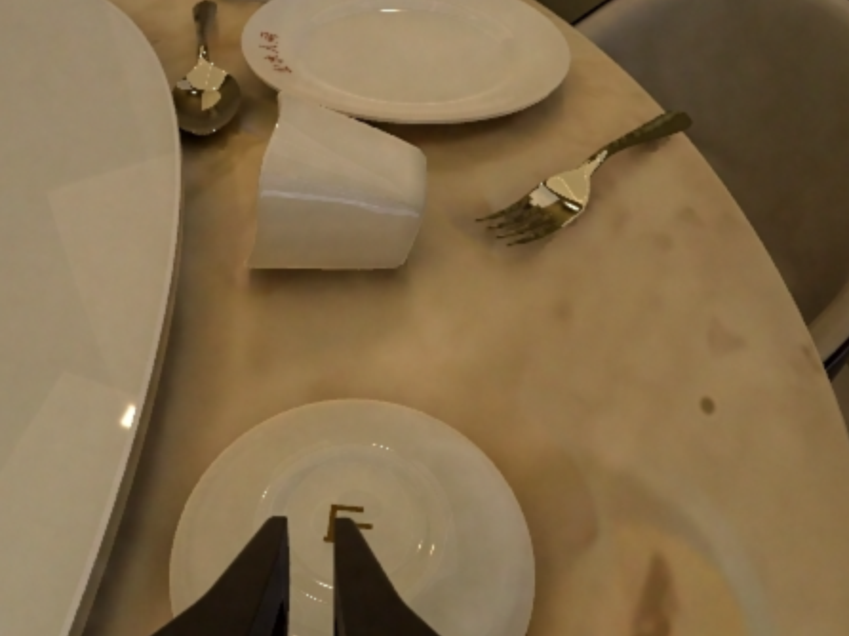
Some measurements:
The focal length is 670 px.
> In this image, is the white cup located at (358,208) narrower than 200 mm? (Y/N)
Y
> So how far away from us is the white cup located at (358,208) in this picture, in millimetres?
251
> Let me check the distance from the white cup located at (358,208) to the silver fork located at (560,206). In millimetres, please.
118
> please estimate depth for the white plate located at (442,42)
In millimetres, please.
408
